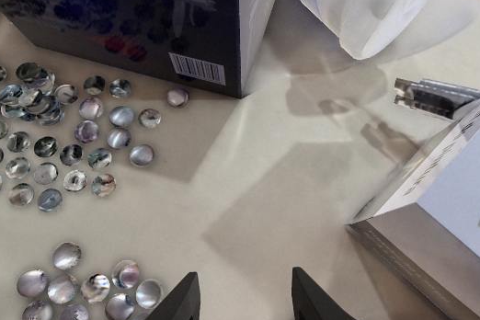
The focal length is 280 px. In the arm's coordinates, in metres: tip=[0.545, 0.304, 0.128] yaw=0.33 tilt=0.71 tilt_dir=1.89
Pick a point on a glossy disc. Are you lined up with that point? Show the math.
Glossy disc: pixel (72, 151)
Going straight down, the gripper lands at: (246, 270)
Offset right in the image ≈ -0.151 m
Offset up in the image ≈ 0.108 m
Image right, in the arm's axes = (cos(yaw), sin(yaw)) = (cos(0.33), sin(0.33)) = (0.946, 0.324)
Image up, in the arm's axes = (-sin(yaw), cos(yaw)) = (-0.324, 0.946)
Move = offset right × image right + offset up × image up = -0.151 × (0.946, 0.324) + 0.108 × (-0.324, 0.946) = (-0.178, 0.053) m
New position = tip + move = (0.545, 0.304) + (-0.178, 0.053) = (0.367, 0.357) m
Length of the move = √((-0.178)² + 0.053²) = 0.186 m
Lined up (within 0.02 m)? 0.186 ≥ 0.02, so no
